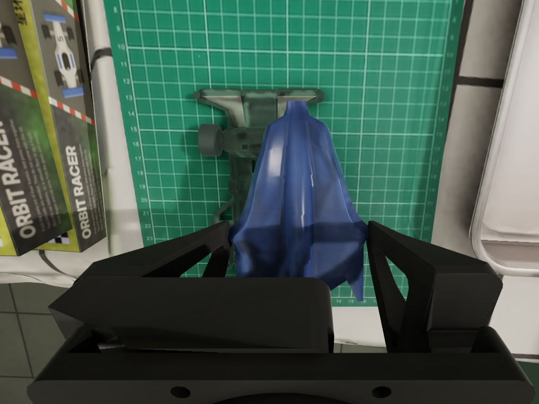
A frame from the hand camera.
Which way should you move, and how far in each direction, so you point directly at the grey wheel near 211,143? Answer in cm. left: 5.6; up: 3.4
How much more forward travel do the fingers need to be level with the grey wheel near 211,143? Answer in cm. Just the number. 4.7
